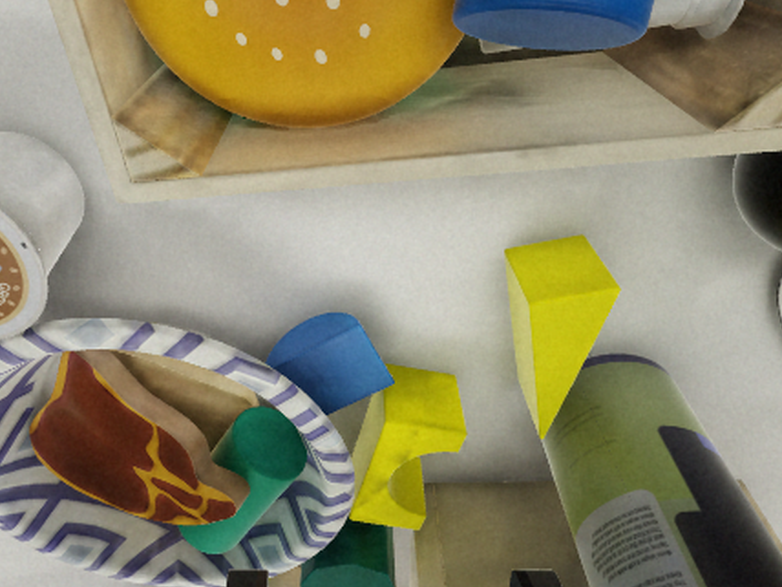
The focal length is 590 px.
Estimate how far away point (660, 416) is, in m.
0.185
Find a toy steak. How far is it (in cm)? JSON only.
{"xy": [94, 416], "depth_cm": 21.0}
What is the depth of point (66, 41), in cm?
9.9
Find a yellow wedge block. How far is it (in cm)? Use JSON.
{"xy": [554, 278], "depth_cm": 17.1}
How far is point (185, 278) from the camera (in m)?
0.204
